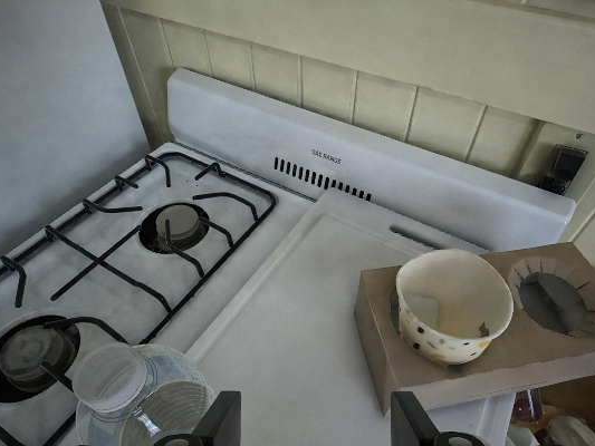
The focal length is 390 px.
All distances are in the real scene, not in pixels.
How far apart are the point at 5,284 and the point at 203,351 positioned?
0.306 meters

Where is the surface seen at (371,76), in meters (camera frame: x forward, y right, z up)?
(0.499, 0.095, 0.189)

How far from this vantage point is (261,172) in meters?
0.615

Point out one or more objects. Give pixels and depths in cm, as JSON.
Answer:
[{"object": "plug", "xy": [567, 173], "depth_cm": 42.6}, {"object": "burner grate", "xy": [11, 264], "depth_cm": 47.9}, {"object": "coffee cup", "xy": [474, 302], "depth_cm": 33.7}]

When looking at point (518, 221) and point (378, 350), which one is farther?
point (518, 221)

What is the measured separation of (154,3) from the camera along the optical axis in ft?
1.894

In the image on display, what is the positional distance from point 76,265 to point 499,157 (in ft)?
1.887

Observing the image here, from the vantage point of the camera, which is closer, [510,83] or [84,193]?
[510,83]

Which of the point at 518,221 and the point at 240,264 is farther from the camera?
the point at 240,264

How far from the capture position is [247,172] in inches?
25.07

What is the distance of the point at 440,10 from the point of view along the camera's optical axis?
391 mm

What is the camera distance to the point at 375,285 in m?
0.347

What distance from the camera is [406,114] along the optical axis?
50.9 centimetres

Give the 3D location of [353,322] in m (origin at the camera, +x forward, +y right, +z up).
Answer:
(0.406, 0.059, -0.105)

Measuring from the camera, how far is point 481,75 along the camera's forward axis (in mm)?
412

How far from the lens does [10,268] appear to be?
507 millimetres

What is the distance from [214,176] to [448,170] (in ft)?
1.188

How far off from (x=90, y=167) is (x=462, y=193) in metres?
0.564
